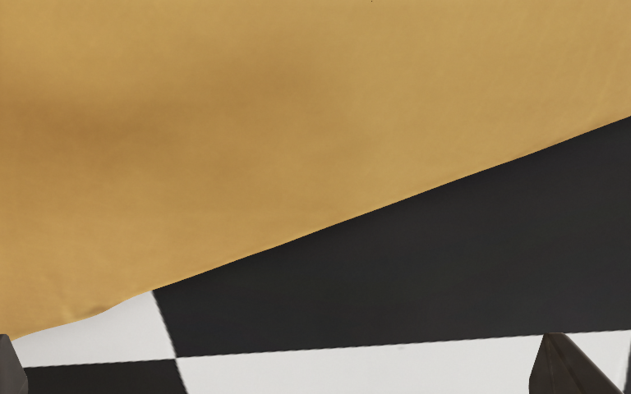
Query: Tell me which of pixel (10, 126) and pixel (99, 329) is more distant from the lens.
a: pixel (99, 329) b: pixel (10, 126)
Result: a
Query: What's the depth of pixel (394, 126) in this frame?
a: 28.1 centimetres b: 15.8 centimetres
Result: b
Query: Of pixel (41, 144) and pixel (135, 318), which has the smaller depth?
a: pixel (135, 318) b: pixel (41, 144)
Result: b
Query: Checking: how far is pixel (145, 173) from my camera right now?
a: 9.5 centimetres b: 16.7 centimetres
Result: b
